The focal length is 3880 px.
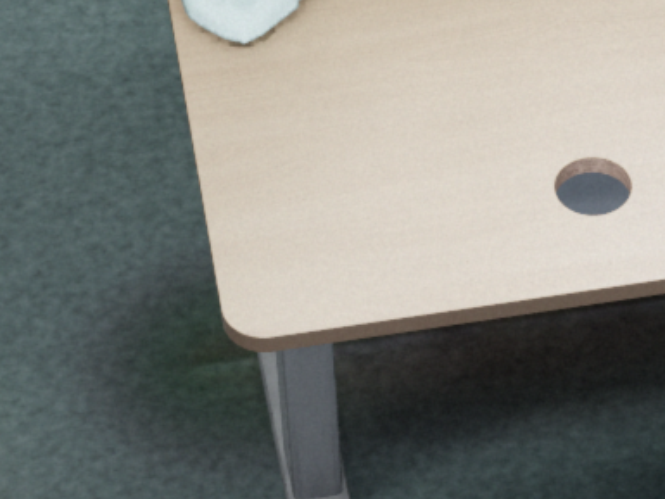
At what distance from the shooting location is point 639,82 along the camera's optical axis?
2.566 metres

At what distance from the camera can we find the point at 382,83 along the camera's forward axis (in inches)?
101.35

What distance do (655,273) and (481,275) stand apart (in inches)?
4.35

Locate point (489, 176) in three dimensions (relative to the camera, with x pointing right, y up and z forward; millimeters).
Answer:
(102, 47, 2517)

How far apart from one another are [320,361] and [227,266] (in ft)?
1.537

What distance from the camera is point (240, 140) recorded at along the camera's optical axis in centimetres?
254.7

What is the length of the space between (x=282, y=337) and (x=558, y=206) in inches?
8.04

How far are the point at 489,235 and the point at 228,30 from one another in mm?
246

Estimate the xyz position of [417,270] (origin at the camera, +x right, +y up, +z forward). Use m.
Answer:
(0.054, -0.013, 2.469)

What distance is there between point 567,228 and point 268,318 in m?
0.203

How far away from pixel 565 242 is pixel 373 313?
0.134 m

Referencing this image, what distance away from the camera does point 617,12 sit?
260.7cm

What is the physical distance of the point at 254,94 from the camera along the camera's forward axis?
257.3 centimetres

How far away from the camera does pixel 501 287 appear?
96.72 inches

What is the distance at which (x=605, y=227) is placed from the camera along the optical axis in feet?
8.155

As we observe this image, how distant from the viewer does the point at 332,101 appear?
2566mm

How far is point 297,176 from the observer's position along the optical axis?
252.4 centimetres

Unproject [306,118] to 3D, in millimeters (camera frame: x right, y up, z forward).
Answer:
(-17, 86, 2557)
